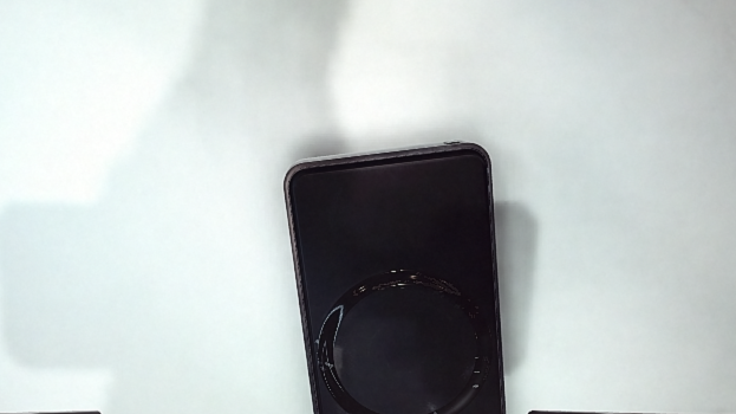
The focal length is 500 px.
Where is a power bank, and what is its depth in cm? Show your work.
Pixel: (386, 267)
Endpoints: (301, 319), (499, 307)
Apparent span = sqrt((499 - 301)^2 + (319 - 307)^2) = 198 px
Actual span ≈ 6.9 cm
Distance from the camera = focal length * actual span / apparent span = 500 * 6.9 / 198 = 17.4 cm
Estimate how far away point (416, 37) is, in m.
0.175
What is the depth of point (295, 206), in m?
0.167
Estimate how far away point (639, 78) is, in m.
0.175
